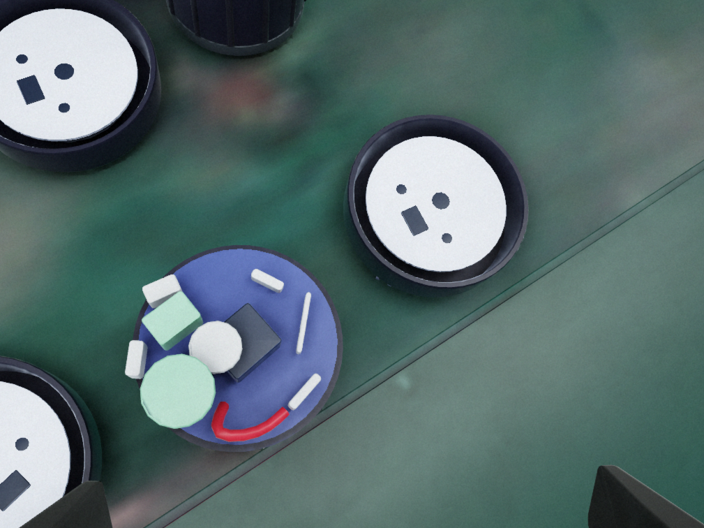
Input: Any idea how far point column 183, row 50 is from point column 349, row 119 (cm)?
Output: They're about 7.1cm apart.
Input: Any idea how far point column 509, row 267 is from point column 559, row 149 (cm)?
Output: They're about 5.8cm apart.
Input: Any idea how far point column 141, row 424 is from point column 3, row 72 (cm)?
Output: They're about 13.0cm apart.
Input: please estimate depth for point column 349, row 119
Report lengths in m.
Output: About 0.257m.
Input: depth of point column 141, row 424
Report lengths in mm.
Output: Point column 141, row 424 sits about 214mm away.
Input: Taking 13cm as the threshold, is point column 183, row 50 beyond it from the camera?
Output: yes
